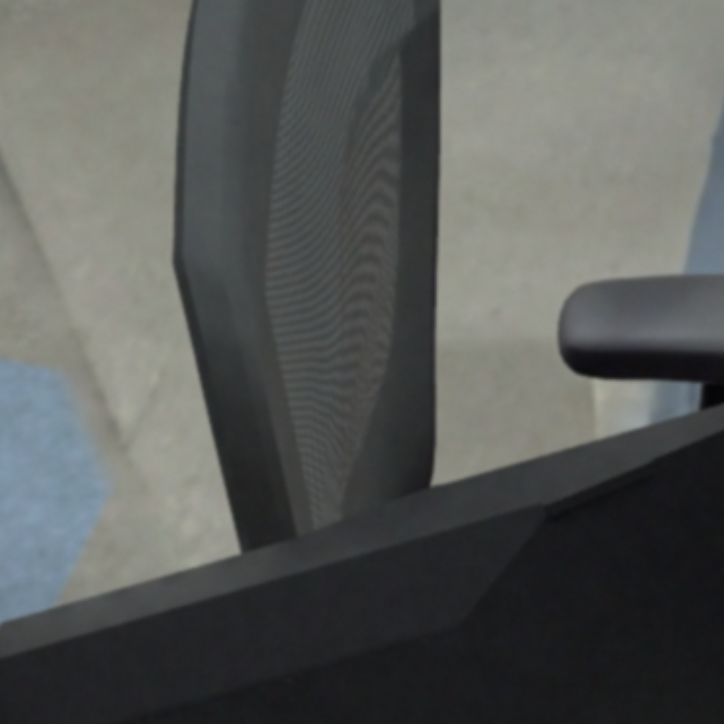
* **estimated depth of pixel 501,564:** 56.9 centimetres.
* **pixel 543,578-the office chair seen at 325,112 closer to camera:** Pixel 543,578.
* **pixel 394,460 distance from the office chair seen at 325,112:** 32.8 centimetres.
